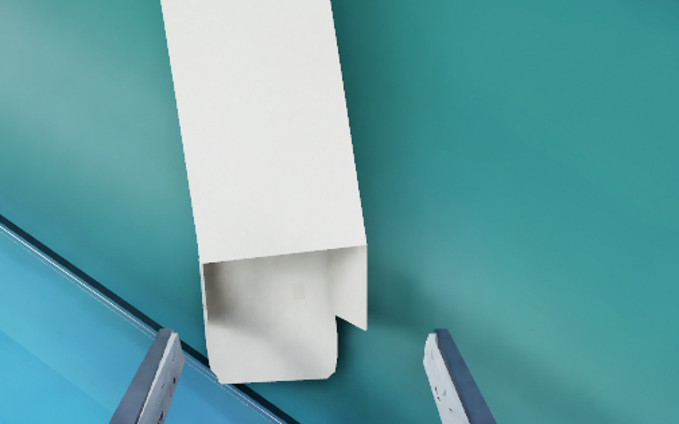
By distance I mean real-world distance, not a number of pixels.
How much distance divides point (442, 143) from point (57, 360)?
0.739 ft

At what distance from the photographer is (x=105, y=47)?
0.198 m

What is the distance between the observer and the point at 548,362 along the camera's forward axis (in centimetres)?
18.4

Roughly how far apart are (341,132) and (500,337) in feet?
0.398

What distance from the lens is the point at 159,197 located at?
7.67 inches

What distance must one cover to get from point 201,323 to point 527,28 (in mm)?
211

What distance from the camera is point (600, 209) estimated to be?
18.5 cm

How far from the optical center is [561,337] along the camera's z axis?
184 millimetres

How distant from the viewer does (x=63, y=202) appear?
0.647ft

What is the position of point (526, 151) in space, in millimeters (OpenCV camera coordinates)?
(85, -27, 187)

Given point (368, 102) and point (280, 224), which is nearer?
point (280, 224)

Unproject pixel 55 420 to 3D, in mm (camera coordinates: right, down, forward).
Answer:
(-150, 110, 188)

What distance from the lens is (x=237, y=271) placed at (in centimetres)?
18.9

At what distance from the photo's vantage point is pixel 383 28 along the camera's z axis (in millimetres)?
191

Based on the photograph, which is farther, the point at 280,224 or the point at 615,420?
the point at 615,420

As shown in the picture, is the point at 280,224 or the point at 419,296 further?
the point at 419,296

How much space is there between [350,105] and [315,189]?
0.063 metres
